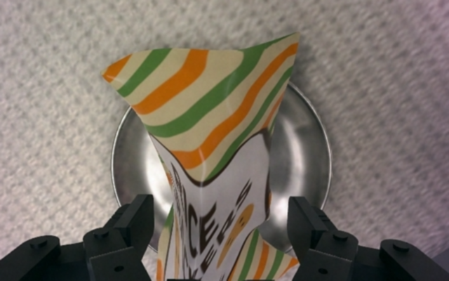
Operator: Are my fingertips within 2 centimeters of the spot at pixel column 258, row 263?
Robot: no
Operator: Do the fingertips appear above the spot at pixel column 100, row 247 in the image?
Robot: Yes.
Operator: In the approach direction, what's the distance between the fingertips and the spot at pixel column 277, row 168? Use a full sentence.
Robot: The remaining forward travel before the fingers are even with the spot at pixel column 277, row 168 is 5.0 centimeters.
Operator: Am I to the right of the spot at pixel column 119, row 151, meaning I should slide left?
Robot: yes
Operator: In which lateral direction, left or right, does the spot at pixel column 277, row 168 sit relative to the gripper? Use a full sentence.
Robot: With the gripper as reference, the spot at pixel column 277, row 168 sits to the right.
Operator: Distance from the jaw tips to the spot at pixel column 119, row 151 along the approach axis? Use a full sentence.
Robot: Along the gripper's pointing direction, the spot at pixel column 119, row 151 lies ahead of the fingertips by 4.2 centimeters.
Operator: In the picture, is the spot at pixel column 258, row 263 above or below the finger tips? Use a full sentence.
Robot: The spot at pixel column 258, row 263 appears below the finger tips in the picture.
